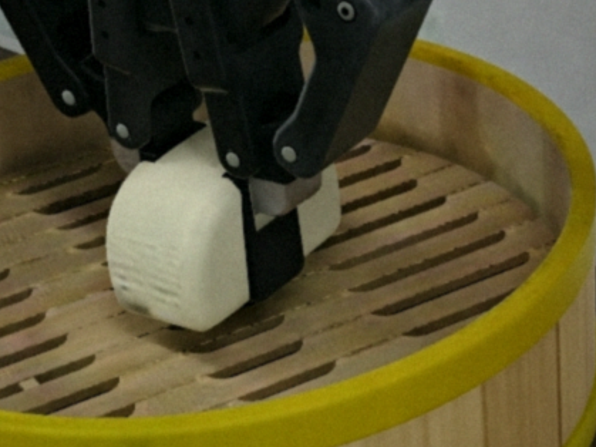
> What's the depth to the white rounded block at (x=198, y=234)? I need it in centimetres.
53.8 cm
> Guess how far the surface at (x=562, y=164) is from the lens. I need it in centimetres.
58.2 cm
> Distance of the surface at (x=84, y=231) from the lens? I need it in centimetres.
62.8 cm
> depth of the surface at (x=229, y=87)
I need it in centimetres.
52.3 cm
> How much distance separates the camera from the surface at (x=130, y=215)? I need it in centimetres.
55.1 cm
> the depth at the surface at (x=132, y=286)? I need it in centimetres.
55.6 cm
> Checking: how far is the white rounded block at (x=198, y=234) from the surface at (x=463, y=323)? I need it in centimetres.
7.9 cm
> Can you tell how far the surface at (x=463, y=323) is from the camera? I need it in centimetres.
56.9 cm
